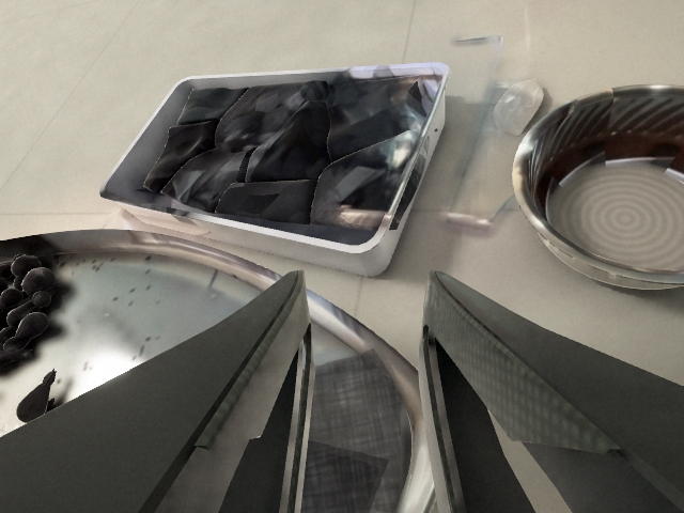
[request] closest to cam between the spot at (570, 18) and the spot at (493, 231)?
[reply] the spot at (493, 231)
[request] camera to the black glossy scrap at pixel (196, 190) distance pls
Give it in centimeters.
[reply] 42.0 cm
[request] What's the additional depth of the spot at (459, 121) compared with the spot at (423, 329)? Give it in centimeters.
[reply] 35.4 cm
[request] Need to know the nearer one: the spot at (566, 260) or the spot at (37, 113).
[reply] the spot at (566, 260)
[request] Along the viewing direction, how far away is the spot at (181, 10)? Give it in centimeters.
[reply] 78.2 cm
